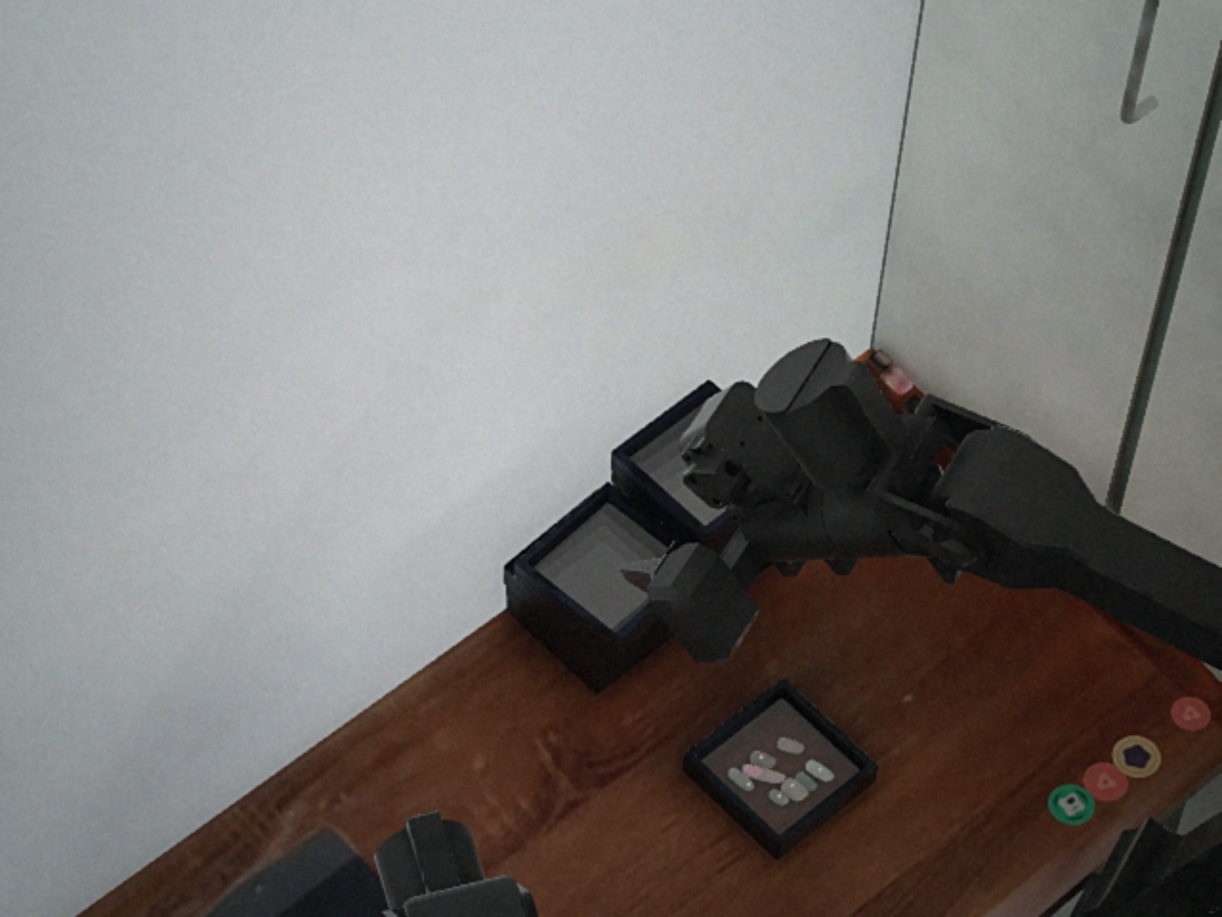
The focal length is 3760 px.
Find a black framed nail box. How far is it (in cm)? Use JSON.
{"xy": [779, 828], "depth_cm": 239.7}
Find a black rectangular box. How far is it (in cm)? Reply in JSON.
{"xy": [552, 642], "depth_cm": 246.9}
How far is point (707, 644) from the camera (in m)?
2.10
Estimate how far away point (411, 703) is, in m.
2.46
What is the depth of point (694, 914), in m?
2.37
